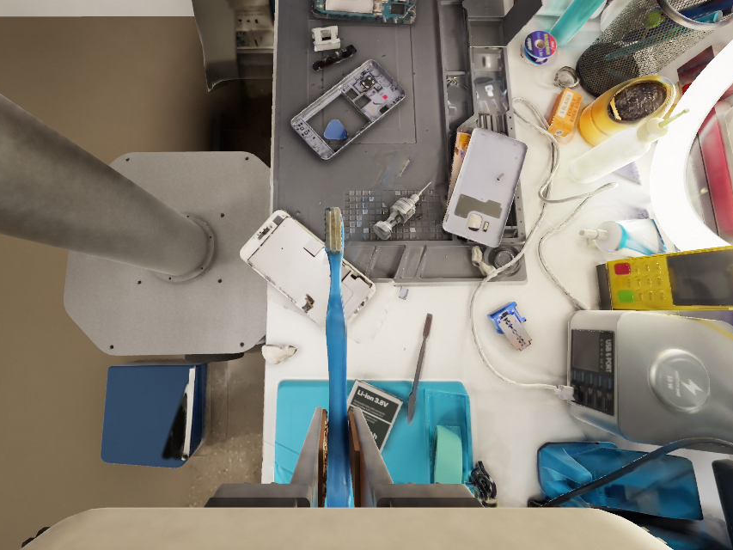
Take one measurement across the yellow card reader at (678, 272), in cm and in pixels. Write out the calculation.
True size ≈ 6.1 cm
Edges: (676, 251), (683, 310)
Size in pixels = √((683 - 676)² + (310 - 251)²) = 59 px
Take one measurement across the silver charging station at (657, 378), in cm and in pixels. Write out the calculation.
True size ≈ 12.4 cm
Edges: (655, 445), (660, 313)
Size in pixels = √((660 - 655)² + (445 - 313)²) = 132 px
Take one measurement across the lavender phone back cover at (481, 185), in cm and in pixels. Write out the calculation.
True size ≈ 7.1 cm
Edges: (457, 177), (513, 196)
Size in pixels = √((513 - 457)² + (196 - 177)²) = 59 px
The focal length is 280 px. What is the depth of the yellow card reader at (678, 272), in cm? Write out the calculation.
Distance from the camera = focal length × true size / size in pixels = 280 × 6.1 / 59 = 28.9 cm
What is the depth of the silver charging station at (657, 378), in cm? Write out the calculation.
Distance from the camera = focal length × true size / size in pixels = 280 × 12.4 / 132 = 26.3 cm
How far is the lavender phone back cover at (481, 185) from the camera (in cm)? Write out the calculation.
Distance from the camera = focal length × true size / size in pixels = 280 × 7.1 / 59 = 33.7 cm
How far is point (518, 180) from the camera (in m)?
0.340
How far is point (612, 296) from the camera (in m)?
0.324
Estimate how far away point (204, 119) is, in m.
1.223
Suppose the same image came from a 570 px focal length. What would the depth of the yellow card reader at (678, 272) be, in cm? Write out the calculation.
Distance from the camera = focal length × true size / size in pixels = 570 × 6.1 / 59 = 58.9 cm
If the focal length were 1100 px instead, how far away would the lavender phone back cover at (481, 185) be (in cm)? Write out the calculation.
Distance from the camera = focal length × true size / size in pixels = 1100 × 7.1 / 59 = 132.4 cm
